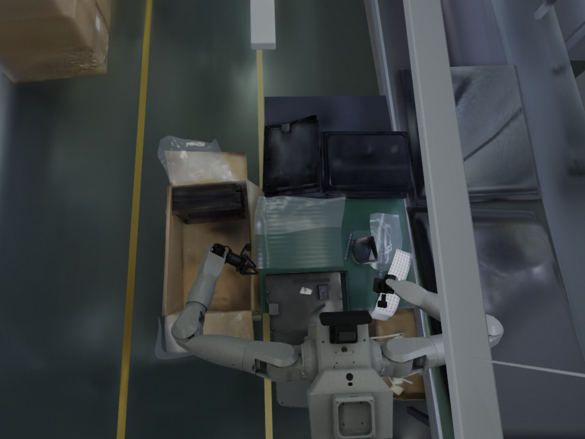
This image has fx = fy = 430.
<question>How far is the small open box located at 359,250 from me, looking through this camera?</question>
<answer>7.5 feet</answer>
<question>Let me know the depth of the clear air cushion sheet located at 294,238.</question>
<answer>7.5 feet</answer>
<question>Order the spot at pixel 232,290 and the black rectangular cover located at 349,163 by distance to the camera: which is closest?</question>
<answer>the black rectangular cover located at 349,163</answer>
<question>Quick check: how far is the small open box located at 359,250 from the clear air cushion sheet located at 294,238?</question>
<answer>1.2 feet</answer>
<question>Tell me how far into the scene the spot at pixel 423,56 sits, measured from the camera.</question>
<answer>3.0 feet</answer>
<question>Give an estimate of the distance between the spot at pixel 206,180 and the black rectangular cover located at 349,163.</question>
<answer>2.7 feet</answer>
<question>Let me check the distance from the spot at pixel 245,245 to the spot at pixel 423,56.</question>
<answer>4.4 feet</answer>
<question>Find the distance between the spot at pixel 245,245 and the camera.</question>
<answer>6.8 feet</answer>
